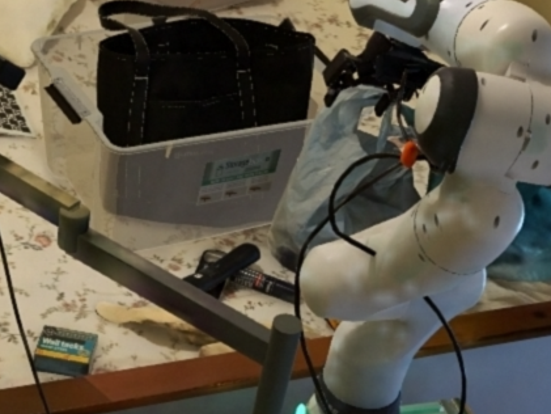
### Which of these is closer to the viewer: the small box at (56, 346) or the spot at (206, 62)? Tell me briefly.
The small box at (56, 346), by the look of it.

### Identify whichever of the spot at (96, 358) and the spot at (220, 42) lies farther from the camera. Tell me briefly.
The spot at (220, 42) is more distant.

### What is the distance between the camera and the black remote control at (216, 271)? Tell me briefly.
The black remote control at (216, 271) sits about 2.31 metres away.

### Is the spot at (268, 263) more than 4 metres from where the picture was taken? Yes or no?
no

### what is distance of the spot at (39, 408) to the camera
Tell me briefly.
1.88 metres.

